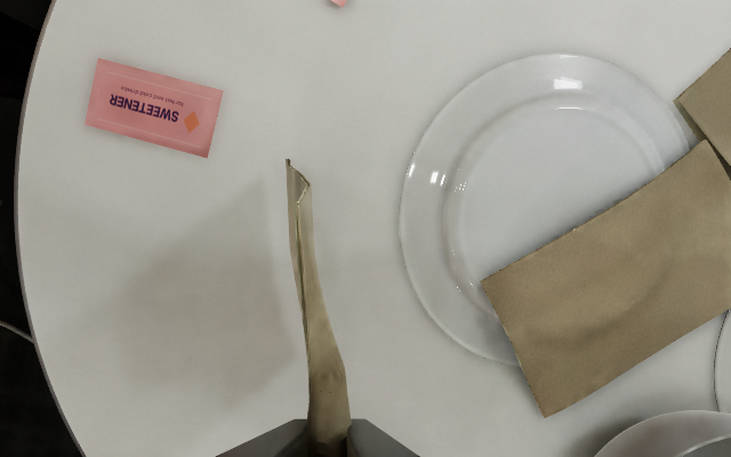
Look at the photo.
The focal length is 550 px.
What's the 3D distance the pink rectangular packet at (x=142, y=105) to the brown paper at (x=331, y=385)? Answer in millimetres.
approx. 218 mm
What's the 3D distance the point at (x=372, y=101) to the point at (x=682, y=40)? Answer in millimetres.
approx. 189 mm
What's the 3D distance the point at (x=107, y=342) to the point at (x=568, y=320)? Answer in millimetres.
approx. 261 mm
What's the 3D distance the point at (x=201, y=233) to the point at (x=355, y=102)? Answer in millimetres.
approx. 111 mm
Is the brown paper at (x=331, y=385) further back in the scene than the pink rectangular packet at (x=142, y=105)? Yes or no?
no
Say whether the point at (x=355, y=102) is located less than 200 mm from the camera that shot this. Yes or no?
no
